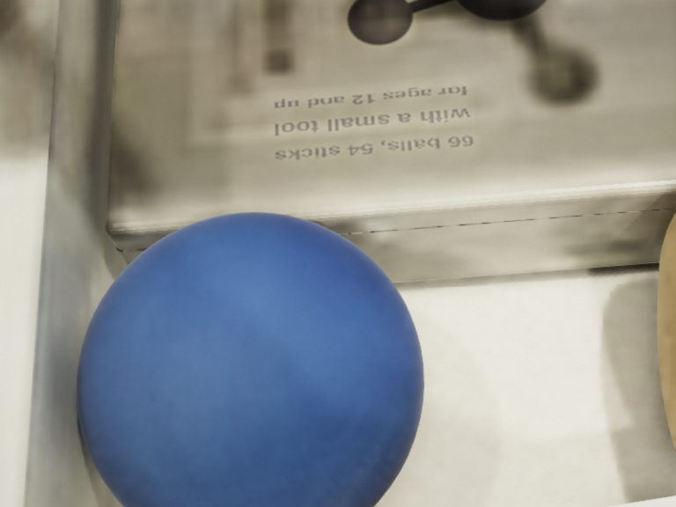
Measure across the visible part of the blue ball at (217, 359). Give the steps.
True span ~ 6.0 cm
Opposite edges: (79, 359), (422, 359)
Span in the image = 422 - 79 = 343 px
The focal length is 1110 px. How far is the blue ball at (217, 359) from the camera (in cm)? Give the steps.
Depth = focal length * true span / span in the image = 1110 * 6.0 / 343 = 19.4 cm
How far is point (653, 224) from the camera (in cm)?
22.7
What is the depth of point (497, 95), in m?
0.225
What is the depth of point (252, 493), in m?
0.181
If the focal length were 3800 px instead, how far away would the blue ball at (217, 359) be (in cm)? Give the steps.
Depth = focal length * true span / span in the image = 3800 * 6.0 / 343 = 66.5 cm
